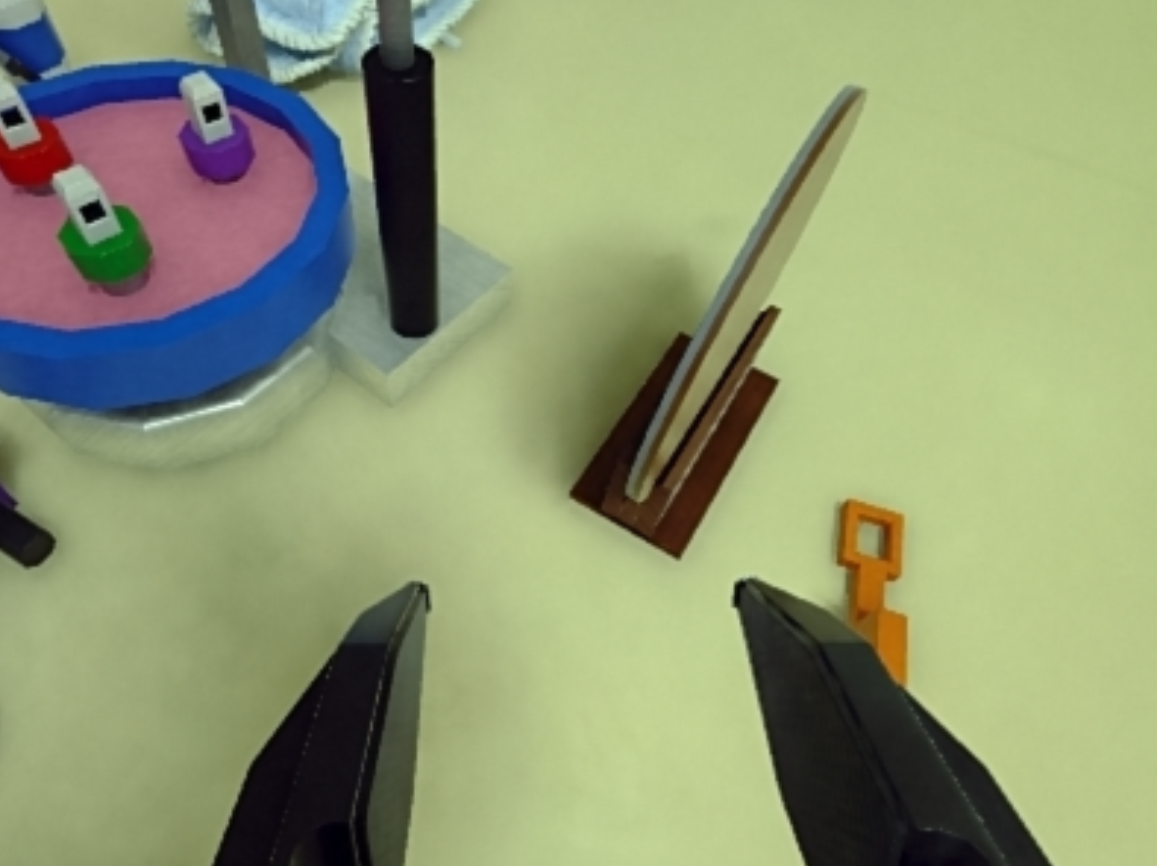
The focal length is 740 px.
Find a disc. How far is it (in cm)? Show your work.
Location: (717, 318)
Edges: (630, 496), (858, 85)
Size in pixels = √((858 − 630)² + (496 − 85)²) = 470 px
Actual size ≈ 12.8 cm
Distance from the camera = focal length × actual size ÷ size in pixels = 740 × 12.8 ÷ 470 = 20.2 cm
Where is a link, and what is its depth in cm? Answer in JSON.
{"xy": [873, 573], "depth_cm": 28.0}
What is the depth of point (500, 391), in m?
0.327
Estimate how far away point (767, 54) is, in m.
0.485
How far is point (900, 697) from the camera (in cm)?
8.1
